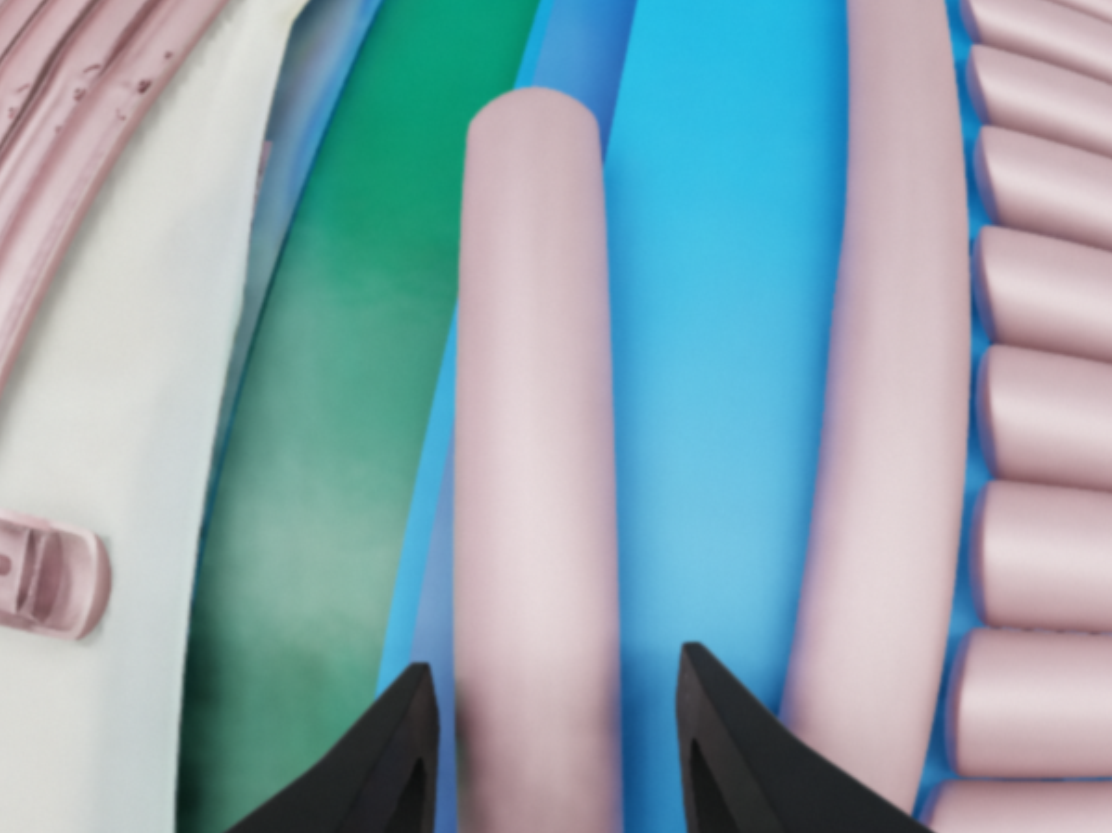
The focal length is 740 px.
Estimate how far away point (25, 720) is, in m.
0.148
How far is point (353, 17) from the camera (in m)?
0.212
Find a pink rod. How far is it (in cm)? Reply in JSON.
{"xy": [554, 702], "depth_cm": 10.8}
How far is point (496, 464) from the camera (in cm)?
11.4
